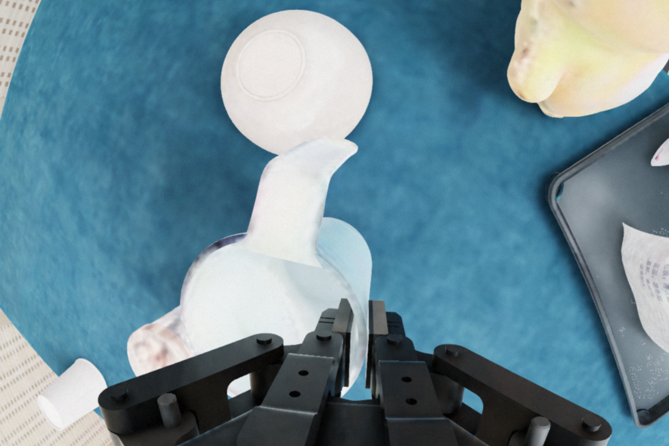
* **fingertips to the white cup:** 0.415 m.
